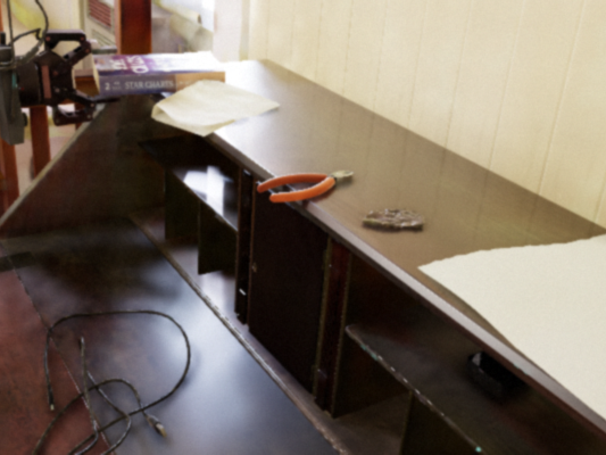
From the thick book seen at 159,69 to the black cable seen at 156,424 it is 550 millimetres.
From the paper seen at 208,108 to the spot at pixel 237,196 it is 134 millimetres.
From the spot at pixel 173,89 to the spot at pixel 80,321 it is 373 millimetres.
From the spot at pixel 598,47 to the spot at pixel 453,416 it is 430 millimetres.
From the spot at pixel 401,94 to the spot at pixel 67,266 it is 571 millimetres.
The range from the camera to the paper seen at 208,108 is 1069 millimetres.
